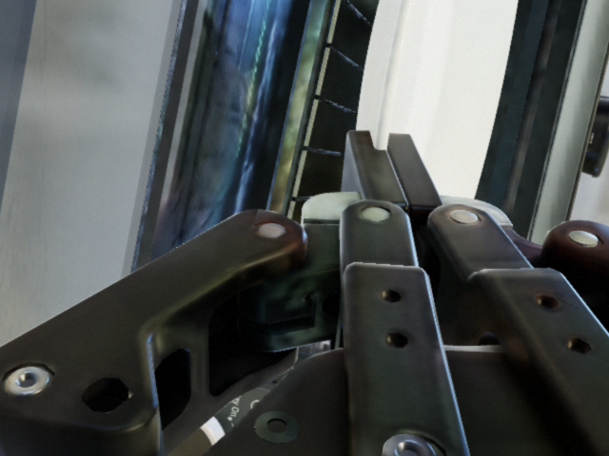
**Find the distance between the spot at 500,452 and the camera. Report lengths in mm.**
roughly 87 millimetres

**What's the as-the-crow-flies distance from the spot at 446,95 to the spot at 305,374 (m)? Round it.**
roughly 0.21 metres

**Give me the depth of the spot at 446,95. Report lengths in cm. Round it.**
roughly 29 centimetres

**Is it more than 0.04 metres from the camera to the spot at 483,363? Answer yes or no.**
yes

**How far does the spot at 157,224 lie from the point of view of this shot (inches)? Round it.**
roughly 14 inches

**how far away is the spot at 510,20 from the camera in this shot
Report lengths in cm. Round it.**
roughly 30 centimetres

